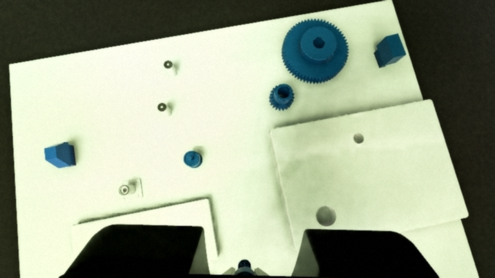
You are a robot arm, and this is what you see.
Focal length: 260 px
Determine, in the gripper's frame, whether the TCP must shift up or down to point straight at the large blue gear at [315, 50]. up
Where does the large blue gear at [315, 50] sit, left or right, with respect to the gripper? right
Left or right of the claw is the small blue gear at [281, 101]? right
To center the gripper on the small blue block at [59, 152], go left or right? left
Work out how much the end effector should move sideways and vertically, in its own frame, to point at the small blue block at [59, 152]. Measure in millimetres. left by 153mm; up by 35mm
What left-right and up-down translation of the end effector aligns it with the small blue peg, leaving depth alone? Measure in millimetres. left by 41mm; up by 25mm
